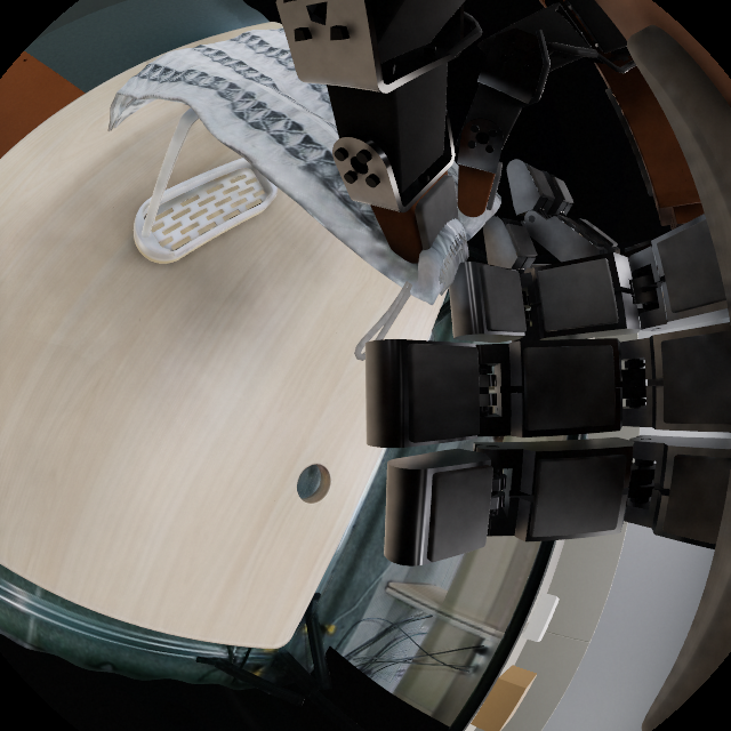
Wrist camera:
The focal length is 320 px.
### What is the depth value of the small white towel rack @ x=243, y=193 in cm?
about 30.6 cm

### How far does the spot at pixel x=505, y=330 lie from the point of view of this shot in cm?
about 11.5 cm

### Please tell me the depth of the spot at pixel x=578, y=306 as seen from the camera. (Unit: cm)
about 10.6 cm

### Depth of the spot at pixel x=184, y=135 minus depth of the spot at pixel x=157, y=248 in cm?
about -11.4 cm

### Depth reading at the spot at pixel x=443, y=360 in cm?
about 8.5 cm

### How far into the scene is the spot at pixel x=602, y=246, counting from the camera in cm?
about 16.2 cm

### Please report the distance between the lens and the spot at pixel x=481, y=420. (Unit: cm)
about 10.1 cm

